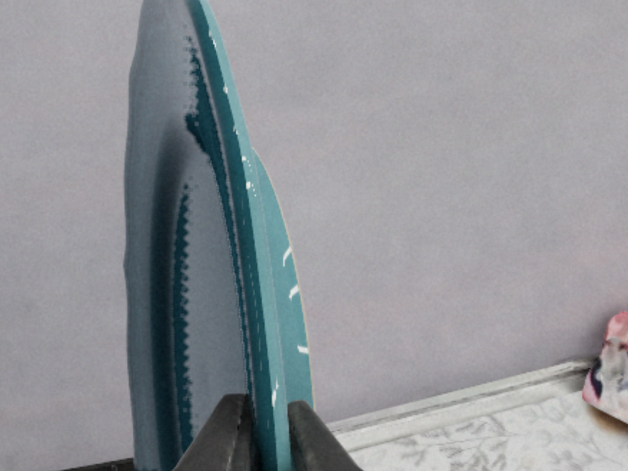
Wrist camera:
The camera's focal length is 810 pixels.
Please report the distance between the lens and pixel (213,440). Reply in plain English. -> Approximately 114 millimetres.
Work out how far pixel (362,460) is from the camera's viewpoint. Reply in plain English. -> Roughly 671 millimetres from the viewpoint.
Depth ordering question: the blue plate seen at (192,224) in front of pixel (316,425) relative to the camera? -> No.
When you look at this photo, can you tell me which of the two, pixel (173,122) or pixel (461,427), is positioned farther away from the camera that took it? Reply in plain English. -> Pixel (461,427) is further.
